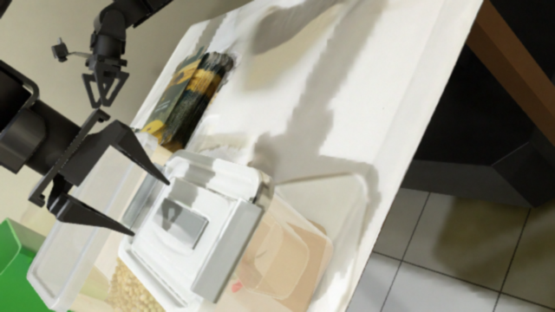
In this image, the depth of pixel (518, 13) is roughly 1182 millimetres.
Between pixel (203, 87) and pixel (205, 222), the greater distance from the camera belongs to pixel (203, 87).
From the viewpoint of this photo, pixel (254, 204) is 408 millimetres away.
